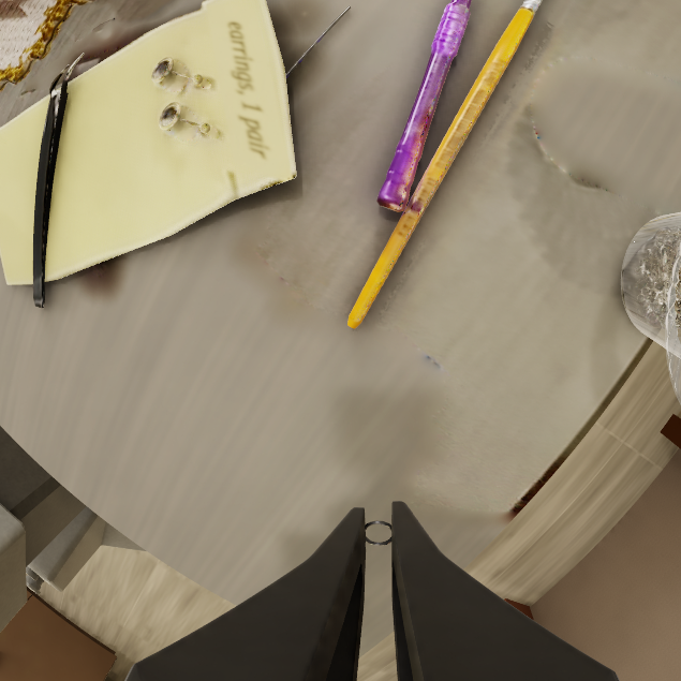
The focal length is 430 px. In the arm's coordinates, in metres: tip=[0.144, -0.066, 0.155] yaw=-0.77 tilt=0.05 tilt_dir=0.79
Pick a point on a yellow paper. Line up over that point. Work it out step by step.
Yellow paper: pixel (153, 175)
Where the gripper would land: (382, 405)
Offset right in the picture ≈ -0.097 m
Offset up in the picture ≈ 0.100 m
Picture right, in the arm's axes = (cos(yaw), sin(yaw)) = (cos(-0.77), sin(-0.77)) = (0.718, -0.696)
Picture up, in the arm's axes = (-sin(yaw), cos(yaw)) = (0.696, 0.718)
Move = offset right * picture right + offset up * picture up = -0.097 * (0.718, -0.696) + 0.100 * (0.696, 0.718) = (0.000, 0.139) m
Goal = tip + move = (0.144, -0.066) + (0.000, 0.139) = (0.144, 0.073) m
Length of the move = sqrt(0.000^2 + 0.139^2) = 0.139 m
Lined up already (within 0.02 m)? 0.139 >= 0.02, so no
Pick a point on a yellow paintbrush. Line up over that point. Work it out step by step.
Yellow paintbrush: pixel (514, 28)
Where the gripper would land: (382, 405)
Offset right in the picture ≈ 0.053 m
Offset up in the picture ≈ 0.158 m
Picture right, in the arm's axes = (cos(yaw), sin(yaw)) = (cos(-0.77), sin(-0.77)) = (0.718, -0.696)
Picture up, in the arm's axes = (-sin(yaw), cos(yaw)) = (0.696, 0.718)
Move = offset right * picture right + offset up * picture up = 0.053 * (0.718, -0.696) + 0.158 * (0.696, 0.718) = (0.148, 0.077) m
Goal = tip + move = (0.144, -0.066) + (0.148, 0.077) = (0.292, 0.011) m
Length of the move = sqrt(0.148^2 + 0.077^2) = 0.167 m
Lined up already (within 0.02 m)? 0.167 >= 0.02, so no
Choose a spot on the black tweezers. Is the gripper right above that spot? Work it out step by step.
Black tweezers: pixel (42, 179)
Where the gripper would land: (382, 405)
Offset right in the picture ≈ -0.163 m
Offset up in the picture ≈ 0.105 m
Picture right, in the arm's axes = (cos(yaw), sin(yaw)) = (cos(-0.77), sin(-0.77)) = (0.718, -0.696)
Picture up, in the arm's axes = (-sin(yaw), cos(yaw)) = (0.696, 0.718)
Move = offset right * picture right + offset up * picture up = -0.163 * (0.718, -0.696) + 0.105 * (0.696, 0.718) = (-0.044, 0.189) m
Goal = tip + move = (0.144, -0.066) + (-0.044, 0.189) = (0.100, 0.123) m
Length of the move = sqrt((-0.044)^2 + 0.189^2) = 0.194 m
Lined up (within 0.02 m)? 0.194 >= 0.02, so no
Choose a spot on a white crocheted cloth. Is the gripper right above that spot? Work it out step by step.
White crocheted cloth: pixel (4, 9)
Where the gripper would land: (382, 405)
Offset right in the picture ≈ -0.227 m
Offset up in the picture ≈ 0.223 m
Picture right, in the arm's axes = (cos(yaw), sin(yaw)) = (cos(-0.77), sin(-0.77)) = (0.718, -0.696)
Picture up, in the arm's axes = (-sin(yaw), cos(yaw)) = (0.696, 0.718)
Move = offset right * picture right + offset up * picture up = -0.227 * (0.718, -0.696) + 0.223 * (0.696, 0.718) = (-0.008, 0.318) m
Goal = tip + move = (0.144, -0.066) + (-0.008, 0.318) = (0.136, 0.252) m
Length of the move = sqrt((-0.008)^2 + 0.318^2) = 0.318 m
Lined up (within 0.02 m)? 0.318 >= 0.02, so no
